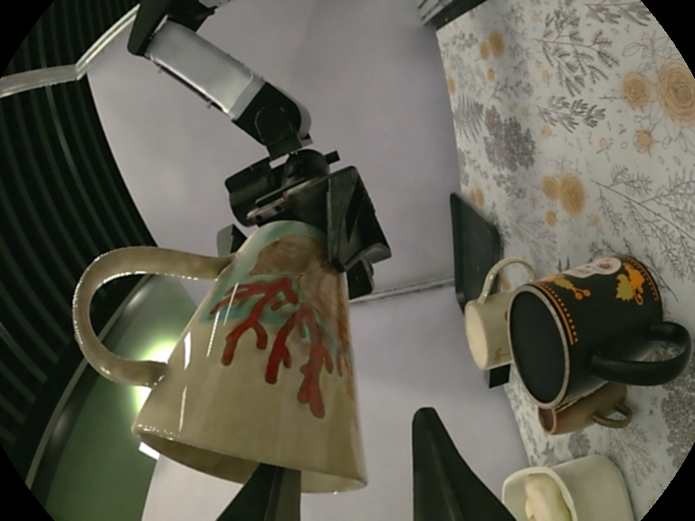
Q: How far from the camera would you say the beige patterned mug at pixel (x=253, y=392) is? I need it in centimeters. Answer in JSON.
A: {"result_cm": 6.7}
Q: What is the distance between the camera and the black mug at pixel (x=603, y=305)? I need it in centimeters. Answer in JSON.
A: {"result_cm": 12.2}
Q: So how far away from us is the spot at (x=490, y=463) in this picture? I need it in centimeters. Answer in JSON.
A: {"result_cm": 37.5}
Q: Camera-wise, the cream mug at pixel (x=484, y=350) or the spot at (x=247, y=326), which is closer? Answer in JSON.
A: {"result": "spot at (x=247, y=326)"}
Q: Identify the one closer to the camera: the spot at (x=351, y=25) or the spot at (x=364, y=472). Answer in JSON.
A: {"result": "spot at (x=364, y=472)"}
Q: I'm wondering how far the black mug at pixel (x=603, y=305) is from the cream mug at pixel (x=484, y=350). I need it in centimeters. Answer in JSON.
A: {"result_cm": 21.0}
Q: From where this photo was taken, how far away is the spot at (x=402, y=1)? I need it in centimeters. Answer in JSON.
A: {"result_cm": 40.2}
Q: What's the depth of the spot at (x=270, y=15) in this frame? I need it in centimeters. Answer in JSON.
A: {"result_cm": 42.0}
